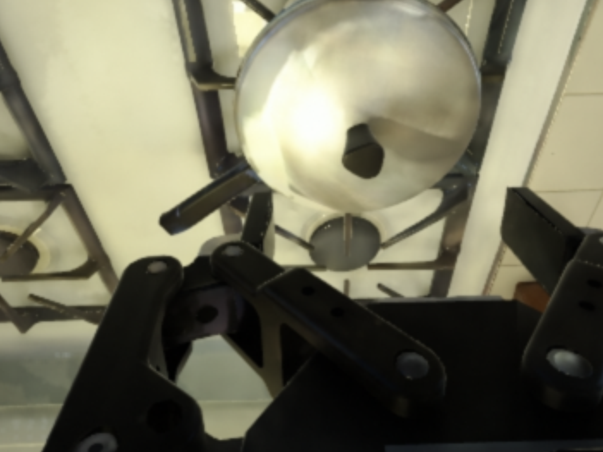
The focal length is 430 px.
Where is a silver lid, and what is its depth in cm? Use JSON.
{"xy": [387, 116], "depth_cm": 26.2}
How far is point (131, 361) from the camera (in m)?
0.078
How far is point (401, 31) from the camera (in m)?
0.238
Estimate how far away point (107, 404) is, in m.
0.070
